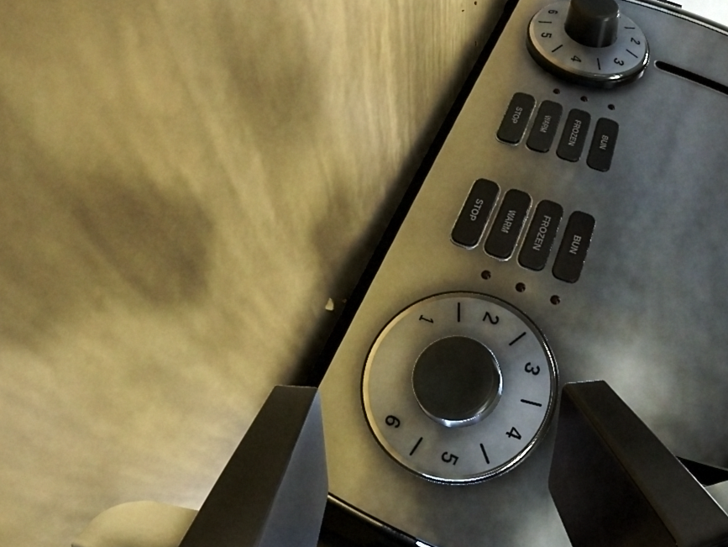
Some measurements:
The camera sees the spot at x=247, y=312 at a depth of 10.0 centimeters.
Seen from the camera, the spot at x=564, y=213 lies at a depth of 12.0 centimeters.
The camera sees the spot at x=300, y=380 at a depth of 14.1 centimeters.
